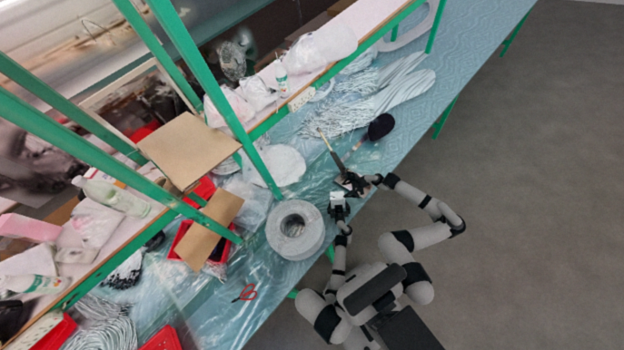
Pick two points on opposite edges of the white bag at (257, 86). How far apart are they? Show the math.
Real size: about 15.4 cm
Edges: (250, 76), (269, 103)
Size in the image = sqrt((269 - 250)^2 + (103 - 76)^2) = 33 px
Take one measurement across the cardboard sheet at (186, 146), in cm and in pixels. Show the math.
Real size: about 27.1 cm
Edges: (158, 168), (213, 127)
Size in the image = sqrt((213 - 158)^2 + (168 - 127)^2) = 69 px
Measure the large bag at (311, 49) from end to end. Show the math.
Real size: about 37.0 cm
Edges: (285, 60), (355, 34)
Size in the image = sqrt((355 - 285)^2 + (60 - 34)^2) = 75 px
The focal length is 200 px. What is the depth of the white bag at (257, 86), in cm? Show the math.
Depth = focal length * real size / size in the image = 200 * 15.4 / 33 = 93.3 cm
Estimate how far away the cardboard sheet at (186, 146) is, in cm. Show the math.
Depth = focal length * real size / size in the image = 200 * 27.1 / 69 = 78.6 cm
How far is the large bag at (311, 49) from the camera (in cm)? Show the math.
Depth = focal length * real size / size in the image = 200 * 37.0 / 75 = 98.7 cm
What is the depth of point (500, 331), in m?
1.388
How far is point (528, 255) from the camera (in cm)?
157.6
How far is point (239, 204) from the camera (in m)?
1.203
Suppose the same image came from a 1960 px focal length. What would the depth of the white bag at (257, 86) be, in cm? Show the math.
Depth = focal length * real size / size in the image = 1960 * 15.4 / 33 = 914.7 cm
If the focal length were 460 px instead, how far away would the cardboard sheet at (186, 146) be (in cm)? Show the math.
Depth = focal length * real size / size in the image = 460 * 27.1 / 69 = 180.7 cm
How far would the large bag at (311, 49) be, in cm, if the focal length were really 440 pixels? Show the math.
Depth = focal length * real size / size in the image = 440 * 37.0 / 75 = 217.1 cm
